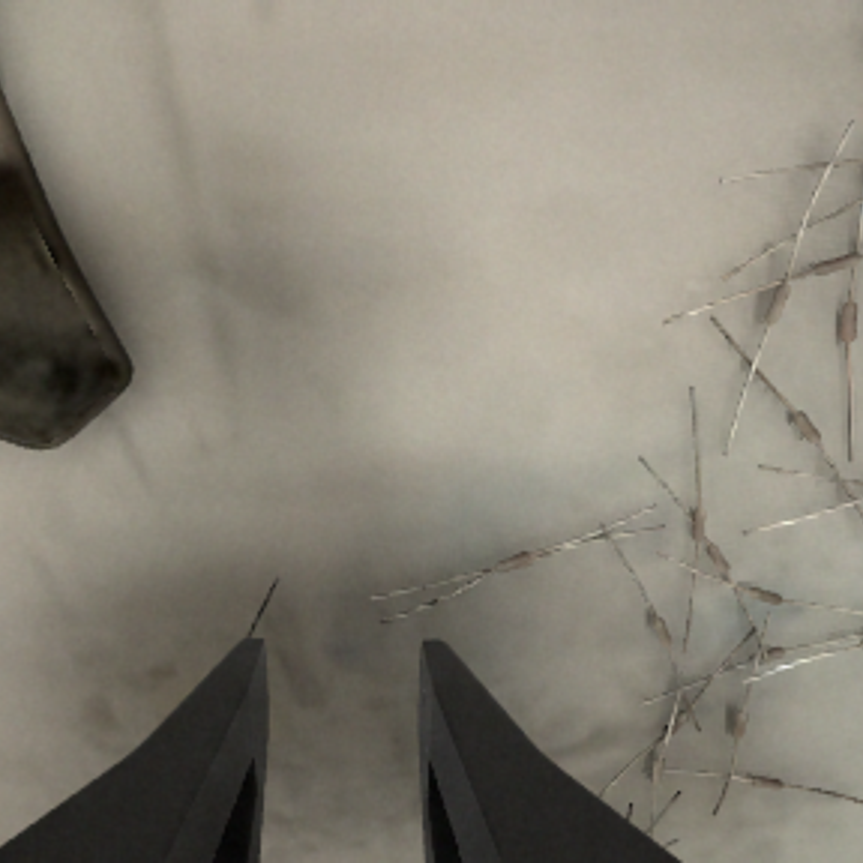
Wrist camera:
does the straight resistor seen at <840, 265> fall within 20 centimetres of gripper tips yes
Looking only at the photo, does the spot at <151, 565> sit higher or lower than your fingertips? higher
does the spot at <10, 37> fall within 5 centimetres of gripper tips no
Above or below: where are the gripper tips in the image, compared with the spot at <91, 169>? below
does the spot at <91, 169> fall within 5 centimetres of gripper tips no
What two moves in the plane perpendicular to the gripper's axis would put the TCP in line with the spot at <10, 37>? 5.1 centimetres to the left, 7.4 centimetres up
